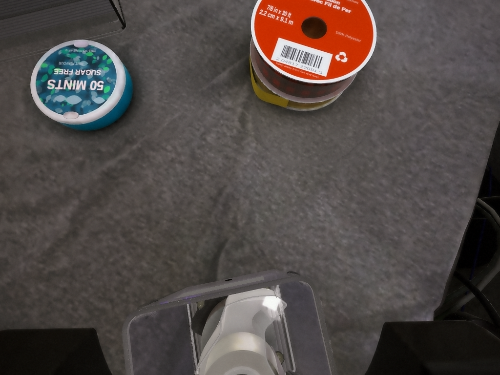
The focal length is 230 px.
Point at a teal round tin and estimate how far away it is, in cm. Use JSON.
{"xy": [69, 77], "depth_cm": 19.3}
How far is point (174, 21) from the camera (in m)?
0.223
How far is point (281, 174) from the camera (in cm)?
20.8
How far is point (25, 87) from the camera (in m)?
0.214
